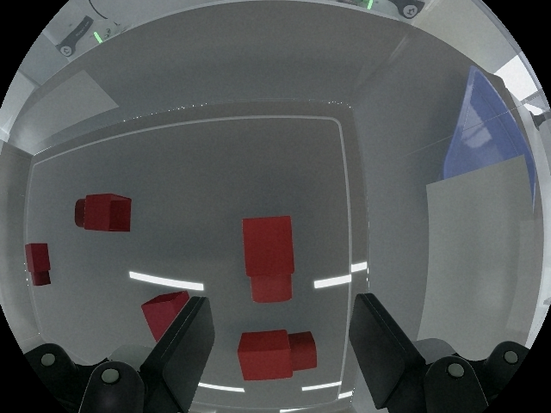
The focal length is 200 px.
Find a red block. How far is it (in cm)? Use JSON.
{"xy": [275, 251], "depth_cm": 12.5}
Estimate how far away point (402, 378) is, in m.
0.027
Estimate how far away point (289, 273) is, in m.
0.124
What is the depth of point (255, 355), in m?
0.116
